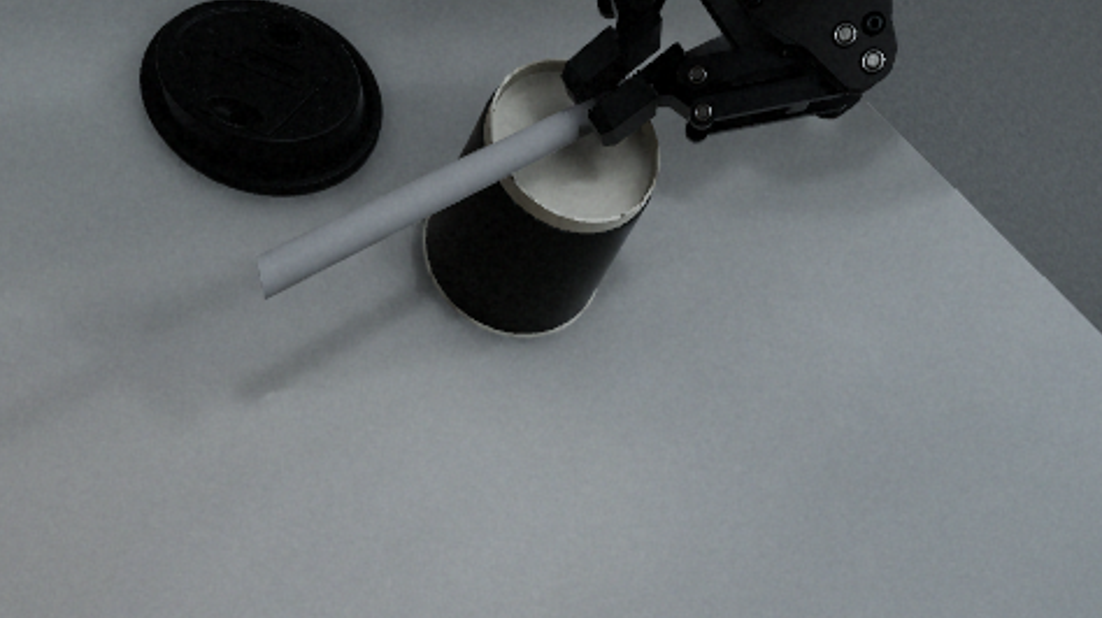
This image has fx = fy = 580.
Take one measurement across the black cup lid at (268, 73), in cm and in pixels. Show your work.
True size ≈ 8.2 cm
Edges: (231, 187), (291, 6)
Apparent size = √((291 - 231)² + (187 - 6)²) = 191 px
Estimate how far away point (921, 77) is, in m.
1.625
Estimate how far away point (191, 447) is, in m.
0.213
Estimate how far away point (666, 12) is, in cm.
33.9
